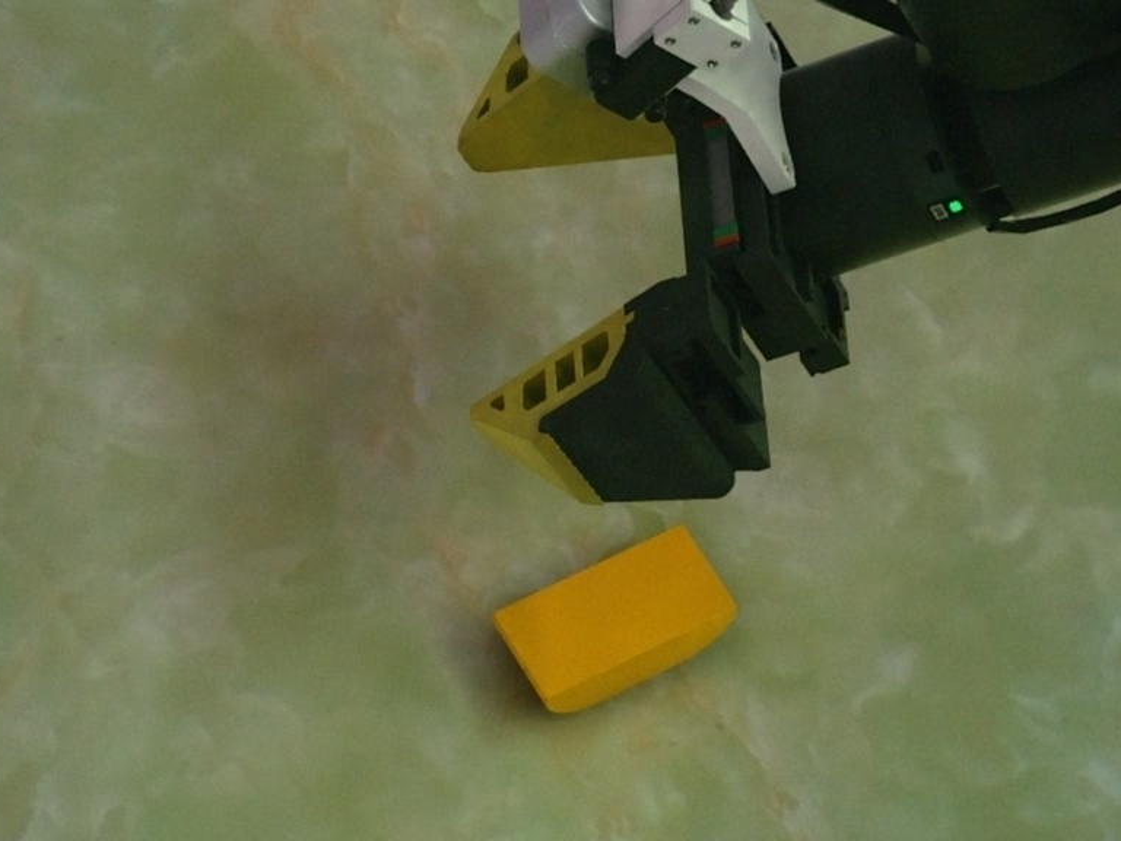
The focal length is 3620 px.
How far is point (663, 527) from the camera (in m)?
1.092
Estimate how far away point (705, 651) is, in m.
1.070
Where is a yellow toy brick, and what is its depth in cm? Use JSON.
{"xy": [599, 659], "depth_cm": 104.0}
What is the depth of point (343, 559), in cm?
108.3
